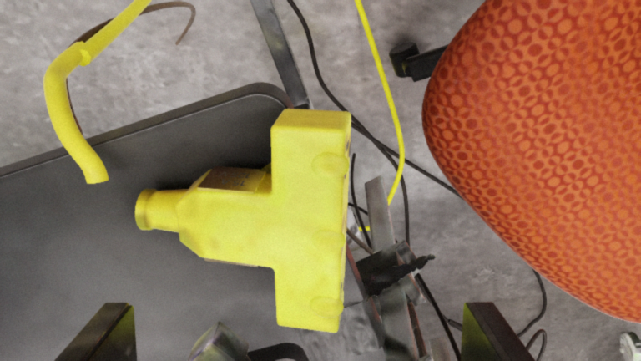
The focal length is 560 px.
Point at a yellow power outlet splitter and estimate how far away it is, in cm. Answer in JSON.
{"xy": [282, 195], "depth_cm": 24.6}
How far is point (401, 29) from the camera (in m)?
1.00
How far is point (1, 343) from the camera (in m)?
0.34
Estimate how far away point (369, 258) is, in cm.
40.7
